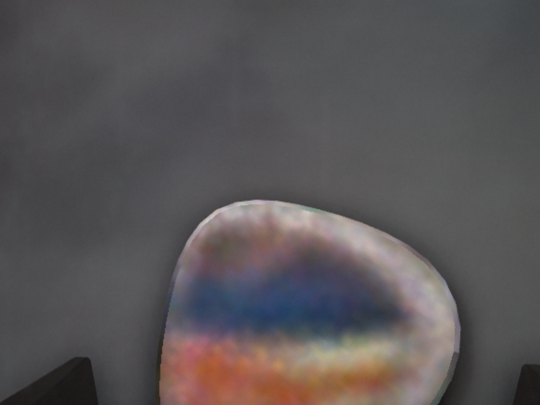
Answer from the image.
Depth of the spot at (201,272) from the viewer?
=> 12.5 cm
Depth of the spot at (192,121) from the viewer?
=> 14.5 cm
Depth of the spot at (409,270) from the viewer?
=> 12.1 cm
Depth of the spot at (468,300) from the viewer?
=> 12.4 cm
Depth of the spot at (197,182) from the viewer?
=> 13.9 cm
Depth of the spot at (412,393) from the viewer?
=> 11.3 cm
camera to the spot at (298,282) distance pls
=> 12.2 cm
